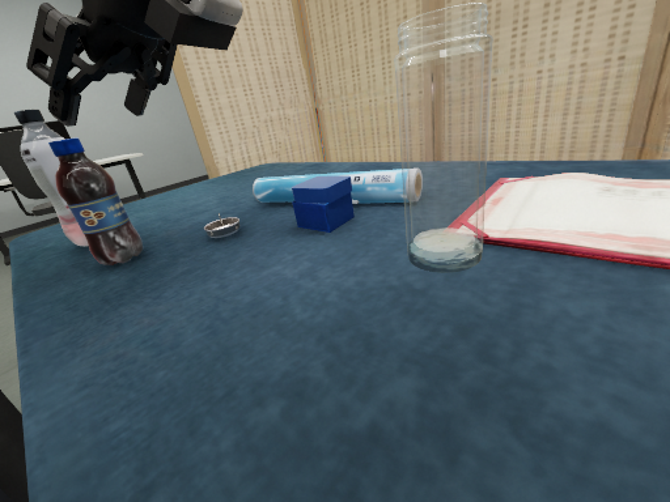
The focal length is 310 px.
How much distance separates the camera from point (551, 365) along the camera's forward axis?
0.562 ft

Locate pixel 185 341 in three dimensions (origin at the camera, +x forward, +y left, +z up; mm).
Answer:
(244, 117, -71)

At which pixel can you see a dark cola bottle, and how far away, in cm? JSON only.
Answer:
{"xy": [105, 230], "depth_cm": 39.6}

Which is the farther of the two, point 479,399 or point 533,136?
point 533,136

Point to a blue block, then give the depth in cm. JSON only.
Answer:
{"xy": [314, 207], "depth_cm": 39.6}

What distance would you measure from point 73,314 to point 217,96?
0.895m

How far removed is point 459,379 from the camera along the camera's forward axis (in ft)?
0.566

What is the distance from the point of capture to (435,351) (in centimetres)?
19.4

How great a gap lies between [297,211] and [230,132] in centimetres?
77.9

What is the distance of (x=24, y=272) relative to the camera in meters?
0.459

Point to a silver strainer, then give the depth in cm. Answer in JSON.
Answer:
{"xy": [229, 230], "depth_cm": 44.8}

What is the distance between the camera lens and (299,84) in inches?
46.52

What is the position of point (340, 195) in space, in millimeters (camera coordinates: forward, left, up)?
(402, -8, 72)

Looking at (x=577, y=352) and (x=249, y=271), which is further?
(x=249, y=271)

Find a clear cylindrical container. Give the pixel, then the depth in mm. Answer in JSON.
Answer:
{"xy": [437, 183], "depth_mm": 238}

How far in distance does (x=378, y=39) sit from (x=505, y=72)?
40.8 centimetres

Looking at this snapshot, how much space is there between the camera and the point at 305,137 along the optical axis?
1246 mm

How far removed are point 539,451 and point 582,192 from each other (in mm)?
335

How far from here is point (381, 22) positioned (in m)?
0.954

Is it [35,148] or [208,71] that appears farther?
[208,71]

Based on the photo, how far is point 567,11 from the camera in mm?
676
